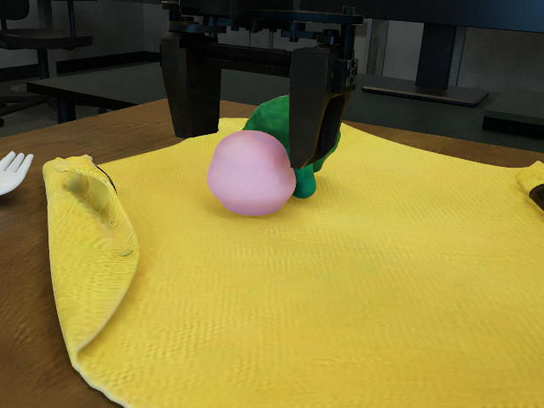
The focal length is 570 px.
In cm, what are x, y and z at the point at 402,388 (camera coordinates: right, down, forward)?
(3.6, 5.0, 15.7)

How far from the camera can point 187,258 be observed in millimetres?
229

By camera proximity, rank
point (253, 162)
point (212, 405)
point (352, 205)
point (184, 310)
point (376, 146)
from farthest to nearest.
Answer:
point (376, 146)
point (352, 205)
point (253, 162)
point (184, 310)
point (212, 405)

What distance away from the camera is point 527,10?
0.981 m

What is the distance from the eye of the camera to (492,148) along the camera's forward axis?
0.425 m

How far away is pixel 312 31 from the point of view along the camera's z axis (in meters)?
0.248

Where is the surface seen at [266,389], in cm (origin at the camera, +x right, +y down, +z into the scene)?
(-0.1, 5.1, 15.6)

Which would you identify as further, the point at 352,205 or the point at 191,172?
the point at 191,172

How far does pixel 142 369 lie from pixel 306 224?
12.3cm

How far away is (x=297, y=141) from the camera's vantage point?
24.4 centimetres

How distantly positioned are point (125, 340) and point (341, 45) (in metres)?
0.139

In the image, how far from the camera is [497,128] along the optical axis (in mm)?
840

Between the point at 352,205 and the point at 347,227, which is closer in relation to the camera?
the point at 347,227

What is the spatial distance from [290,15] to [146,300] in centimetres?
12.1

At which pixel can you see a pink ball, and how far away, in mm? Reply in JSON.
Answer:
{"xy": [252, 170], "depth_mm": 256}

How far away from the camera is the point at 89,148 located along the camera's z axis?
0.369 m

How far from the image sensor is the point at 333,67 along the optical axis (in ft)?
0.751

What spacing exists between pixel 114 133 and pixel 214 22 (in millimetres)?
181
